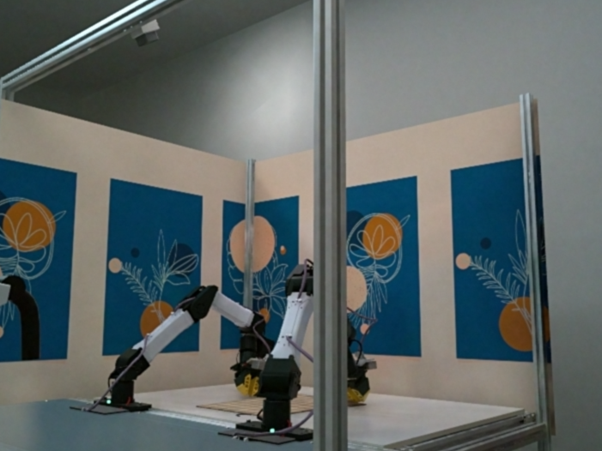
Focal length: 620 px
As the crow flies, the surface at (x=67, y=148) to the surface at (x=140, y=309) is 0.6 meters.
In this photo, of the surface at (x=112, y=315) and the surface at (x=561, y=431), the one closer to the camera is the surface at (x=112, y=315).
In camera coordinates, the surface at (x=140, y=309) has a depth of 2.2 meters.
